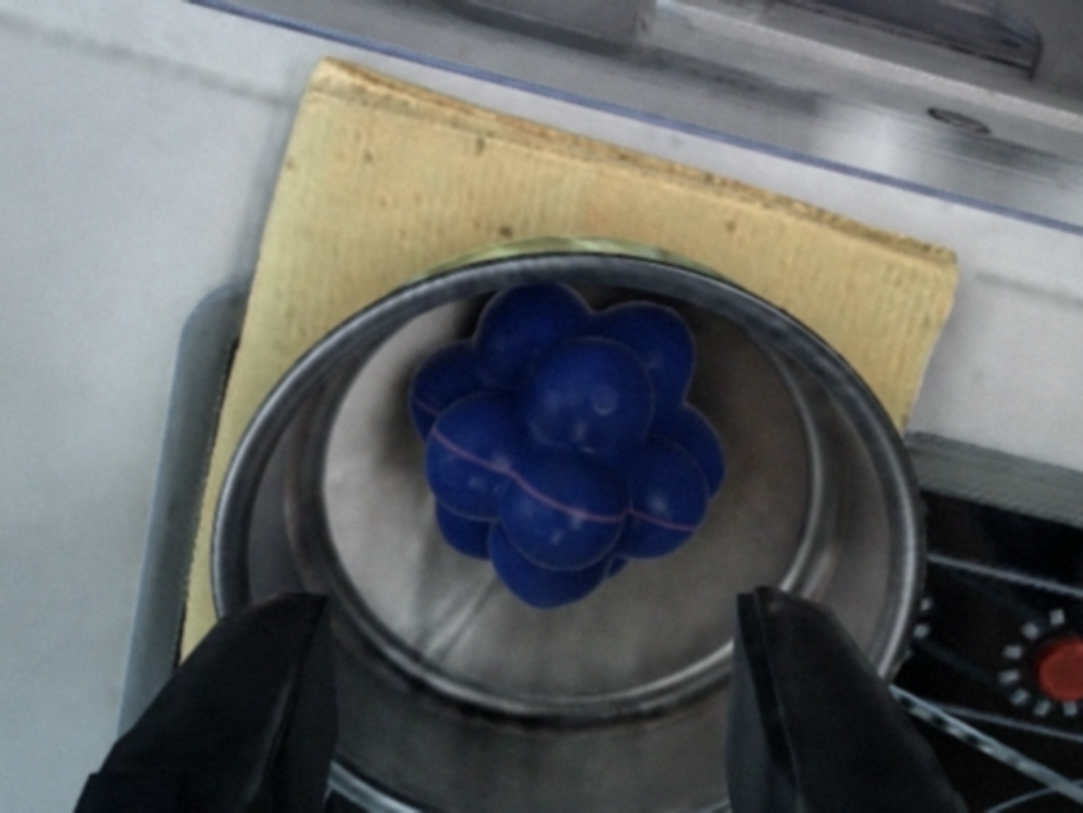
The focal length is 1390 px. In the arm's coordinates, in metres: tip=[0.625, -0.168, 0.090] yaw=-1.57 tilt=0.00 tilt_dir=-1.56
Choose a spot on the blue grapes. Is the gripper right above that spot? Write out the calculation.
Blue grapes: pixel (534, 473)
Spot straight below the gripper: (519, 547)
Offset right in the image ≈ 0.002 m
Offset up in the image ≈ 0.014 m
Image right, in the arm's axes = (cos(yaw), sin(yaw)) = (cos(-1.57), sin(-1.57)) = (0.001, -1.000)
Image up, in the arm's axes = (-sin(yaw), cos(yaw)) = (1.000, 0.001)
Move = offset right * image right + offset up * image up = 0.002 * (0.001, -1.000) + 0.014 * (1.000, 0.001) = (0.014, -0.002) m
Goal = tip + move = (0.625, -0.168) + (0.014, -0.002) = (0.639, -0.170) m
Distance to move = sqrt(0.014^2 + (-0.002)^2) = 0.014 m
Lined up (within 0.02 m)? 0.014 < 0.02, so yes
